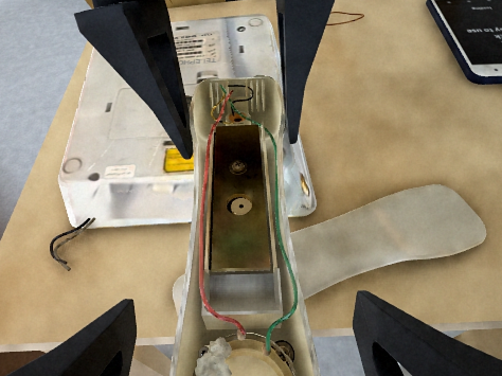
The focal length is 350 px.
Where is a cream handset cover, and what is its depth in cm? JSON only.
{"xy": [411, 211], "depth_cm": 22.4}
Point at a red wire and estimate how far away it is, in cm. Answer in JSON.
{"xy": [207, 160], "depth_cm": 15.7}
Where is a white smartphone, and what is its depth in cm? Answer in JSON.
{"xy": [485, 15], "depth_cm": 35.6}
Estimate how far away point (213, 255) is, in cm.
13.2
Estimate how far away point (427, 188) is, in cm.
24.1
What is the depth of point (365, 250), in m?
0.202
